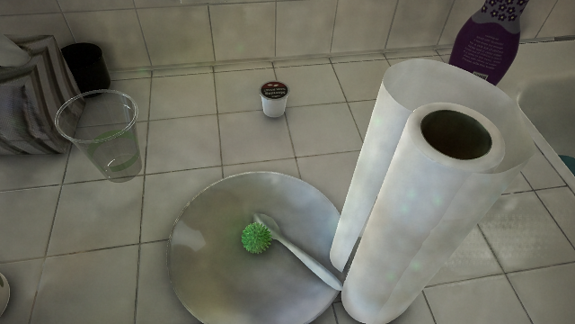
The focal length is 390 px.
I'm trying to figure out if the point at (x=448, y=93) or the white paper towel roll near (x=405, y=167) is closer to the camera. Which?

the white paper towel roll near (x=405, y=167)

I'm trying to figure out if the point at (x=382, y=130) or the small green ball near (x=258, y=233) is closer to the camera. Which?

the point at (x=382, y=130)

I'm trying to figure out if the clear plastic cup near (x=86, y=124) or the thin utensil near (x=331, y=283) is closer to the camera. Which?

the thin utensil

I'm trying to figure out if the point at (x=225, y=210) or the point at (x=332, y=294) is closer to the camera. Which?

the point at (x=332, y=294)

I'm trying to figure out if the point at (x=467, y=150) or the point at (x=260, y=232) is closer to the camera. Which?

the point at (x=467, y=150)

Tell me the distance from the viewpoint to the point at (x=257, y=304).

43.8 centimetres

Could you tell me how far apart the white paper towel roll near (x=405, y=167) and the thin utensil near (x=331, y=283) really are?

23.0 centimetres

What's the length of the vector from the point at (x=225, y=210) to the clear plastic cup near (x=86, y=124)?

21.9 centimetres

